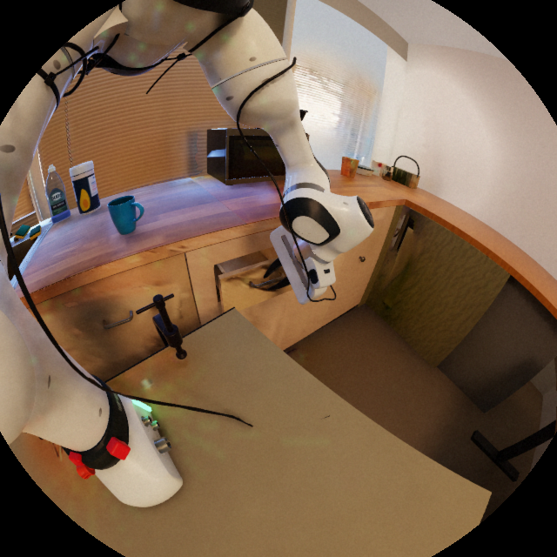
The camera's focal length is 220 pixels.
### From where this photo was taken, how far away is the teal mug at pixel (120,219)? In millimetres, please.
About 449 millimeters.

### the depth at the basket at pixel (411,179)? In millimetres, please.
About 1450 millimeters.

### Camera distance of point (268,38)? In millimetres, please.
About 142 millimeters.

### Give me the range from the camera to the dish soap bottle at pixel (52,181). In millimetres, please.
About 462 millimeters.

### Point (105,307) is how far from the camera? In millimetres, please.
About 440 millimeters.

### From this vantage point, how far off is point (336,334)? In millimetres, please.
About 1383 millimeters.

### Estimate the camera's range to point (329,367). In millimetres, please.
About 1185 millimeters.

